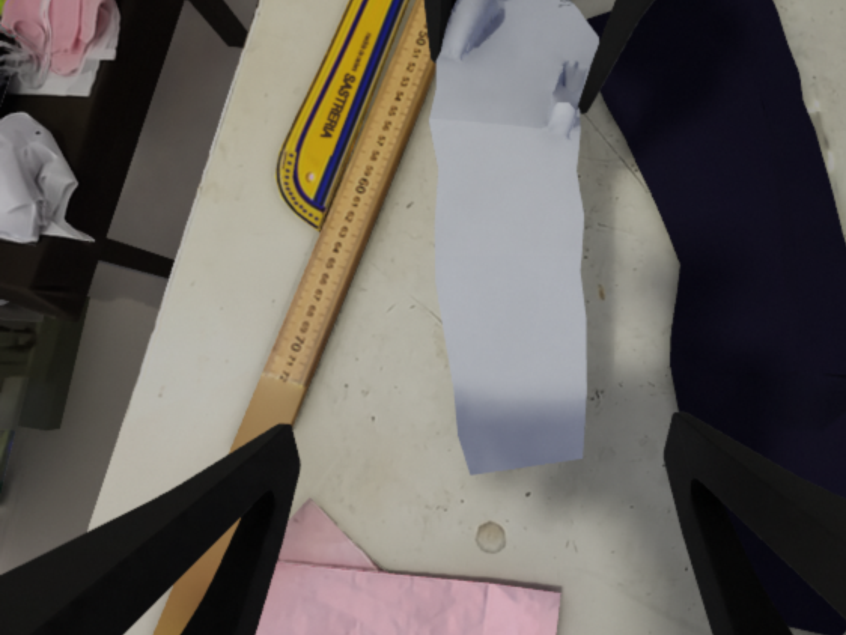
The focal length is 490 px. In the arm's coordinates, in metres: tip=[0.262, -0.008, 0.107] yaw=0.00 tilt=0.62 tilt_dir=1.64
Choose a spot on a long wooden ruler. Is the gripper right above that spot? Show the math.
Long wooden ruler: pixel (353, 208)
Spot straight below the gripper: (489, 414)
Error right in the image ≈ -0.086 m
Error up in the image ≈ 0.113 m
Image right, in the arm's axes = (cos(yaw), sin(yaw)) = (cos(0.00), sin(0.00)) = (1.000, 0.000)
Image up, in the arm's axes = (-sin(yaw), cos(yaw)) = (0.000, 1.000)
Move = error right · image right + error up · image up = -0.086 · (1.000, 0.000) + 0.113 · (0.000, 1.000) = (-0.086, 0.113) m
New position = tip + move = (0.262, -0.008) + (-0.086, 0.113) = (0.176, 0.105) m
Length of the move = √((-0.086)² + 0.113²) = 0.142 m
Lined up (within 0.02 m)? 0.142 ≥ 0.02, so no
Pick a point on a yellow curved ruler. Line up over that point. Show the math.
Yellow curved ruler: pixel (336, 113)
Spot straight below the gripper: (489, 414)
Error right in the image ≈ -0.099 m
Error up in the image ≈ 0.175 m
Image right, in the arm's axes = (cos(yaw), sin(yaw)) = (cos(0.00), sin(0.00)) = (1.000, 0.000)
Image up, in the arm's axes = (-sin(yaw), cos(yaw)) = (0.000, 1.000)
Move = error right · image right + error up · image up = -0.099 · (1.000, 0.000) + 0.175 · (0.000, 1.000) = (-0.099, 0.175) m
New position = tip + move = (0.262, -0.008) + (-0.099, 0.175) = (0.163, 0.167) m
Length of the move = √((-0.099)² + 0.175²) = 0.201 m
Already lined up (within 0.02 m)? 0.201 ≥ 0.02, so no
